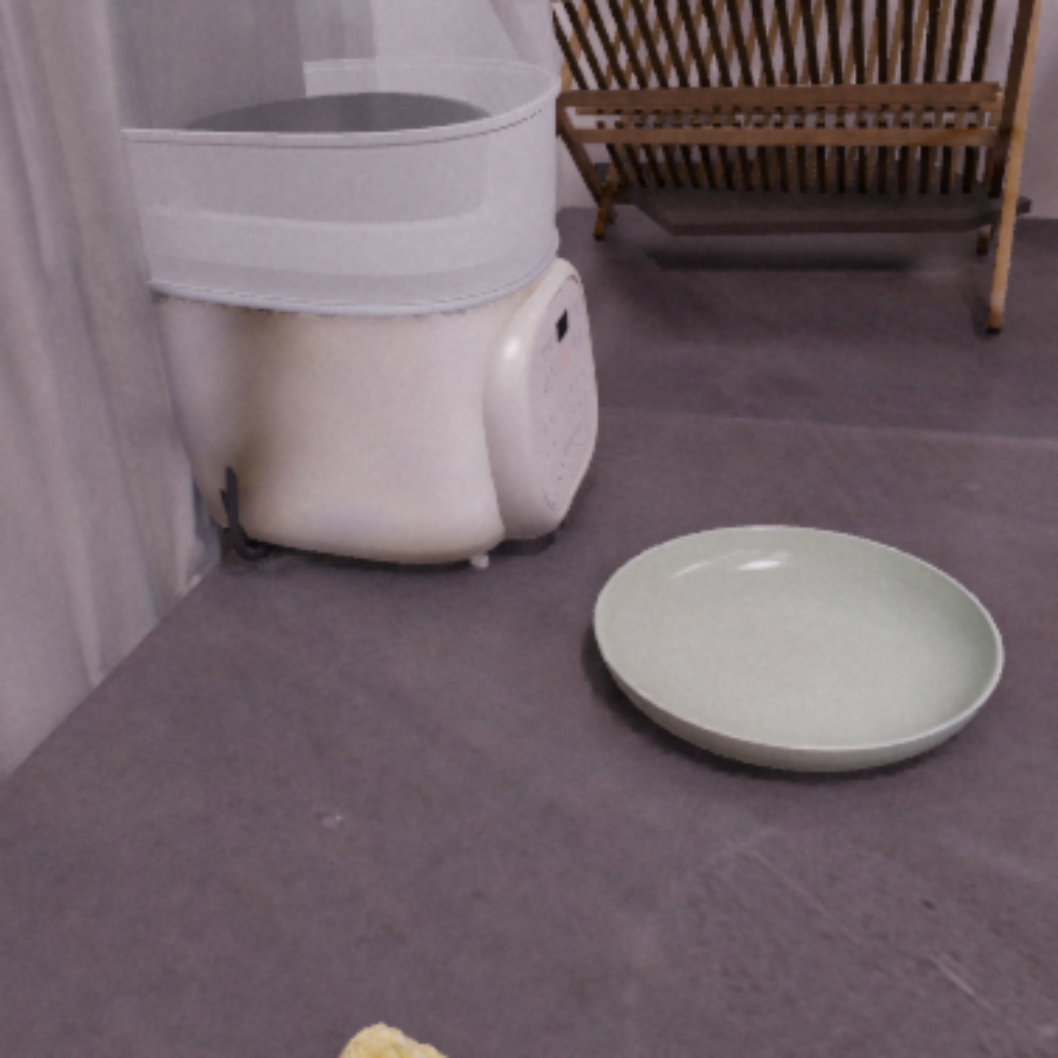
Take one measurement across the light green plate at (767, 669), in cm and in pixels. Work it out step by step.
True size ≈ 19.5 cm
Opposite edges: (601, 648), (1001, 648)
Apparent size = 1001 − 601 = 400 px
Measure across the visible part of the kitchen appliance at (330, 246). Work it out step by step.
True size ≈ 23.1 cm
Opposite edges: (148, 268), (555, 220)
Apparent size = √((555 − 148)² + (268 − 220)²) = 410 px
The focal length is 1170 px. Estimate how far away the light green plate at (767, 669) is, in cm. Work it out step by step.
Depth = focal length × true size ÷ apparent size = 1170 × 19.5 ÷ 400 = 57.0 cm
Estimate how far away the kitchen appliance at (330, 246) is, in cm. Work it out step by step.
Depth = focal length × true size ÷ apparent size = 1170 × 23.1 ÷ 410 = 65.9 cm
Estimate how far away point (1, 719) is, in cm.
56.8
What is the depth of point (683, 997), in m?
0.436
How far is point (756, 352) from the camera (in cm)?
100.0
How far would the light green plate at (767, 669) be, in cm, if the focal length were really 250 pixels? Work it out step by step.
Depth = focal length × true size ÷ apparent size = 250 × 19.5 ÷ 400 = 12.2 cm
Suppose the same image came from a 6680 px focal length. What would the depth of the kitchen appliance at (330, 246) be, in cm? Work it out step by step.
Depth = focal length × true size ÷ apparent size = 6680 × 23.1 ÷ 410 = 376.4 cm
